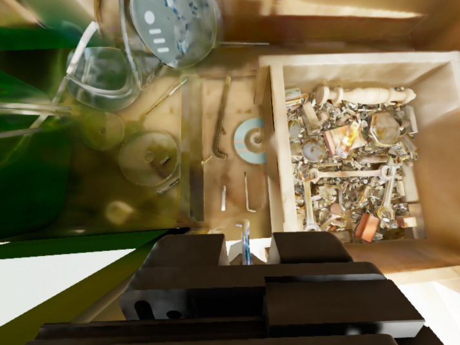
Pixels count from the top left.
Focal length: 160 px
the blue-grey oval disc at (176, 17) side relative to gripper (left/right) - left
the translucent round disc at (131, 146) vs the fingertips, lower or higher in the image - higher
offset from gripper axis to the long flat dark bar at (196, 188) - 9.6 cm left, then 2.9 cm down
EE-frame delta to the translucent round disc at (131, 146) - 22.8 cm left, then 4.8 cm up, then 22.4 cm forward
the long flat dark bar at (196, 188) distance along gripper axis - 18.4 cm
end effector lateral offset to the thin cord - 16.8 cm left
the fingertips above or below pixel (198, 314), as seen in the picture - above
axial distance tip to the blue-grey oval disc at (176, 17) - 23.8 cm
